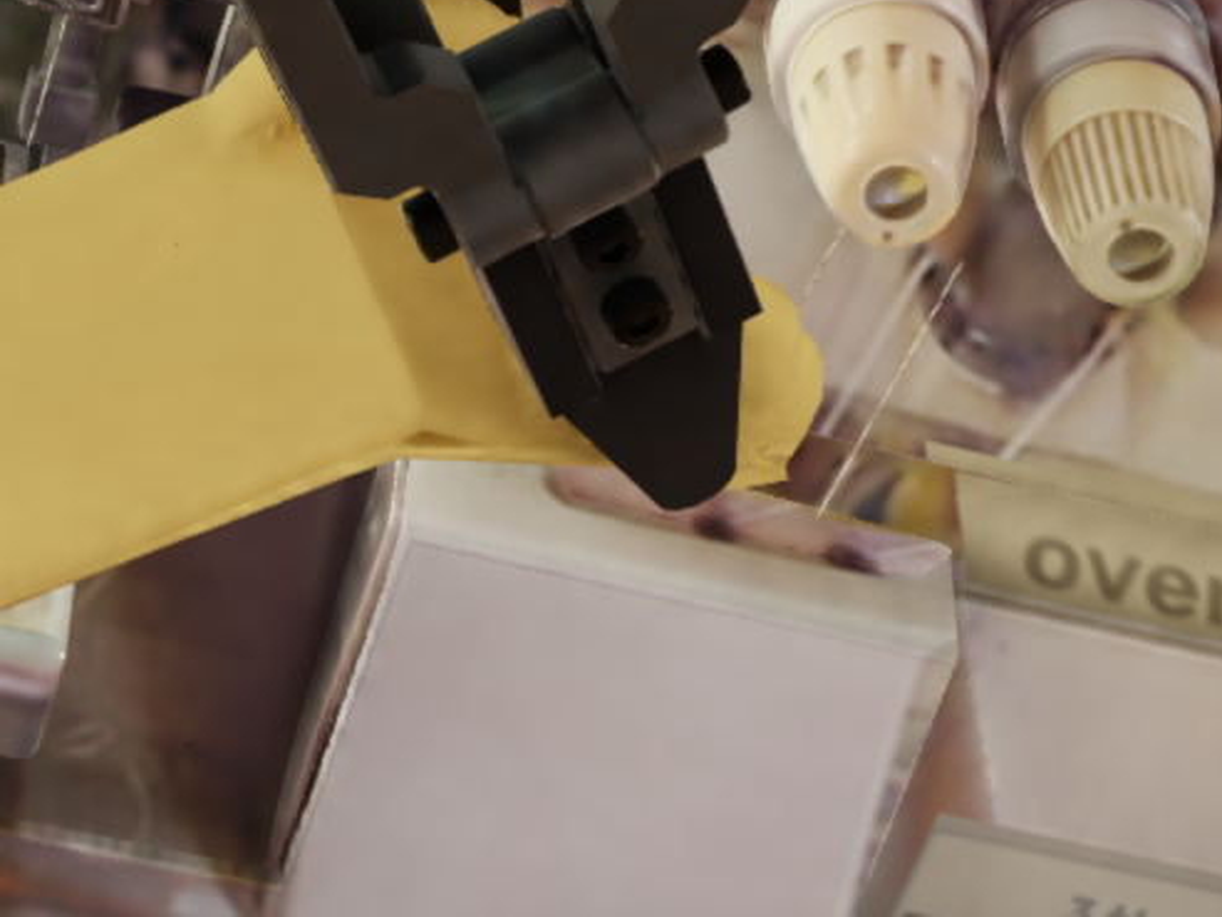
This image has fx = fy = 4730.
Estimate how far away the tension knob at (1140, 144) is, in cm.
55.5
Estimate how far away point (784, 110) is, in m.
0.55
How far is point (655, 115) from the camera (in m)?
0.36
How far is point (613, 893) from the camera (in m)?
0.60
